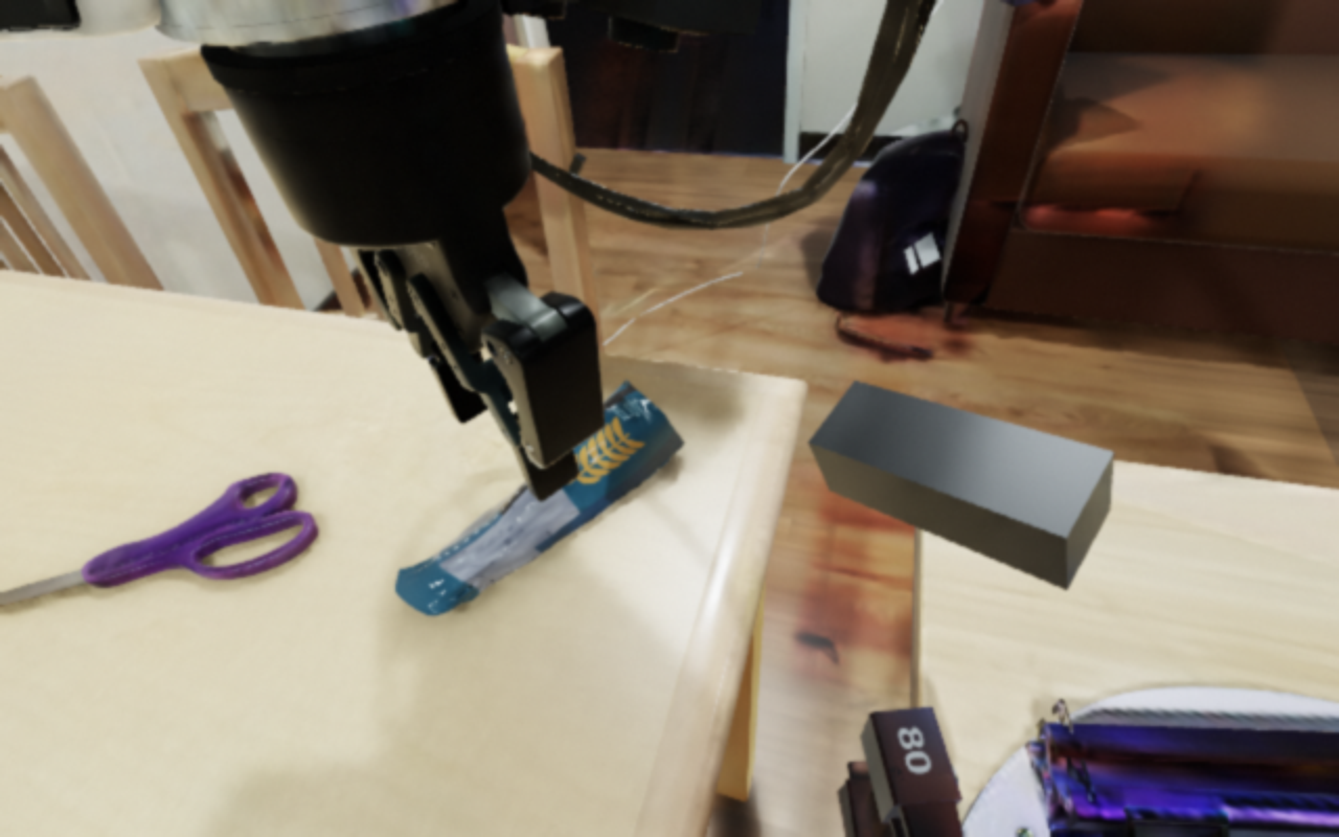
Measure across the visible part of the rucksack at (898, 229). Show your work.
Real span ≈ 27.2 cm
Edge pixels: (839, 219), (945, 237)
Apparent span = √((945 − 839)² + (237 − 219)²) = 108 px
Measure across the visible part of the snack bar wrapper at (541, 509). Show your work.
Real span ≈ 15.2 cm
Edge pixels: (420, 612), (660, 410)
Apparent span = √((660 − 420)² + (612 − 410)²) = 314 px
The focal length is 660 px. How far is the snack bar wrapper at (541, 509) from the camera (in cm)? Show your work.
Distance = focal length × real span ÷ apparent span = 660 × 15.2 ÷ 314 = 31.9 cm
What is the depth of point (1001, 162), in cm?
127.0
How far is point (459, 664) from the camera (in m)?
0.30
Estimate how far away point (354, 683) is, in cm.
30.1
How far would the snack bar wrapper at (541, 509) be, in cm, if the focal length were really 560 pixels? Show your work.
Distance = focal length × real span ÷ apparent span = 560 × 15.2 ÷ 314 = 27.1 cm
